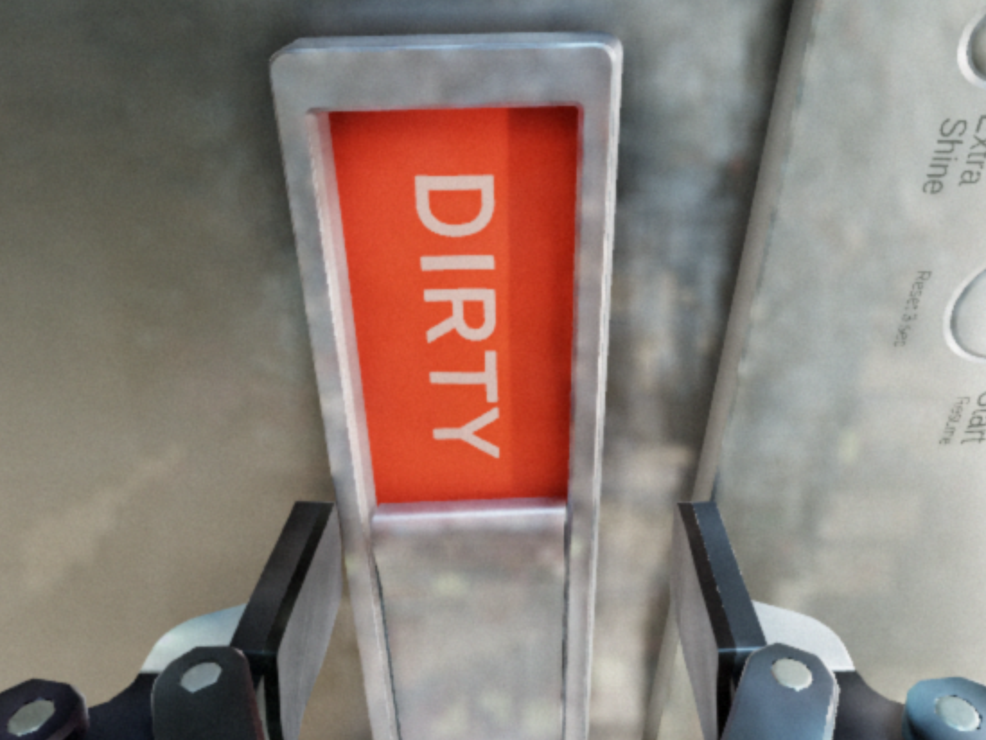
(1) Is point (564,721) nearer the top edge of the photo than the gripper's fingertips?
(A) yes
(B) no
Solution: (B) no
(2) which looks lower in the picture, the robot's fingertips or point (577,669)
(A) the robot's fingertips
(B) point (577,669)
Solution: (B) point (577,669)
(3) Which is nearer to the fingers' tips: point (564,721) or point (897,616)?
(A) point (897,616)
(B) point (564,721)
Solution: (B) point (564,721)
